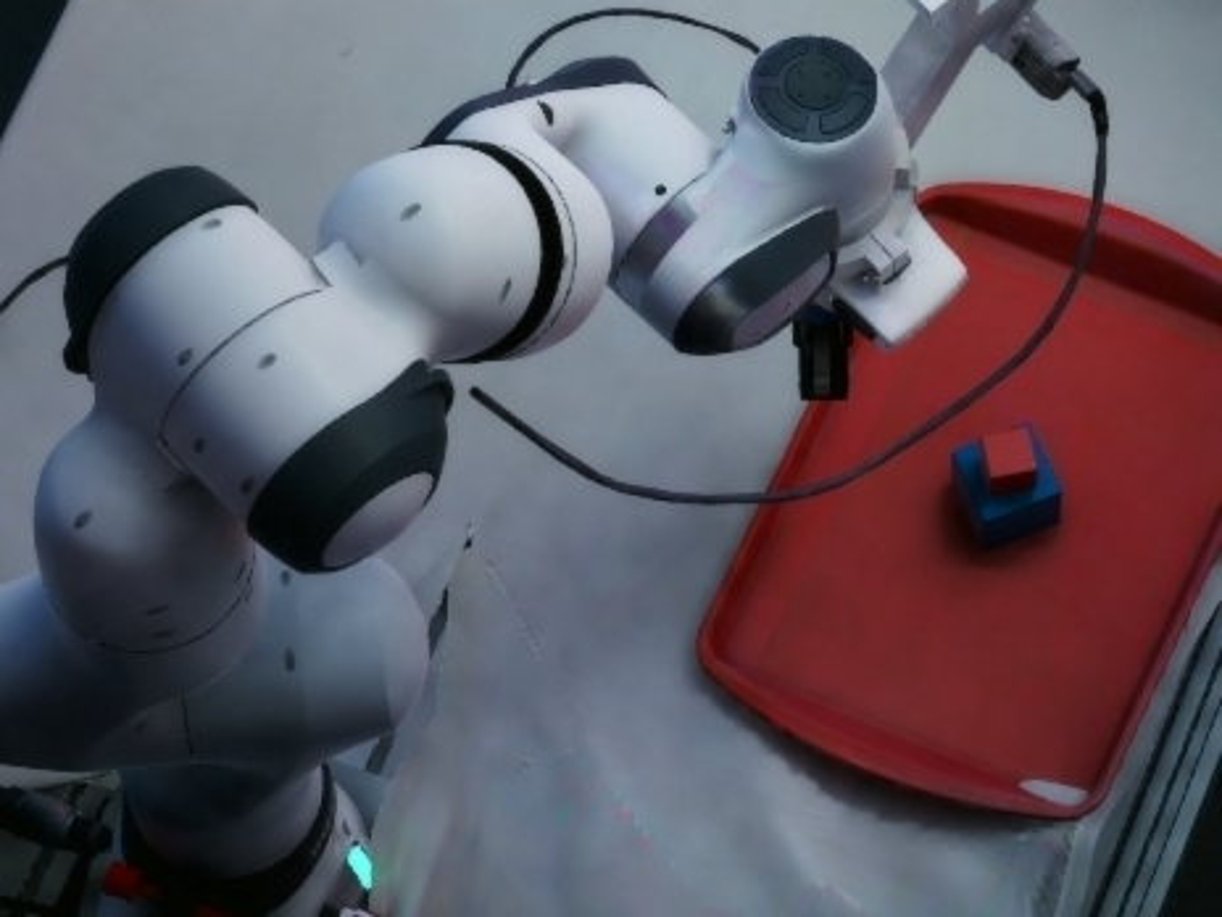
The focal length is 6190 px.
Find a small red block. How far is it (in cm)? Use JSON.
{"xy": [1004, 467], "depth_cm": 361.3}
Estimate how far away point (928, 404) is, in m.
3.72
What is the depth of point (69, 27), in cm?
387.5
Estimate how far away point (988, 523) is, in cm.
363.5
